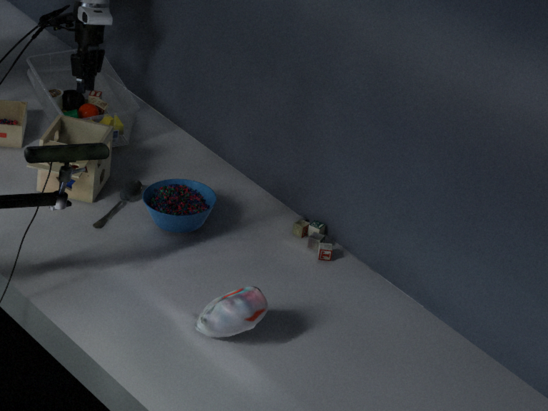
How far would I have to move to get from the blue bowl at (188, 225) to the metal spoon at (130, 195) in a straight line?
0.22 metres.
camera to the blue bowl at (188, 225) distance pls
4.10 metres.
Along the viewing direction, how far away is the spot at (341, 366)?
3.76 metres.
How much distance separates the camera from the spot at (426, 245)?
3.93 metres.
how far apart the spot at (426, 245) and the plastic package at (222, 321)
0.53 metres.
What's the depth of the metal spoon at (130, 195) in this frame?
4.24 metres.
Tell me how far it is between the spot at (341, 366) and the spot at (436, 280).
0.33 metres.
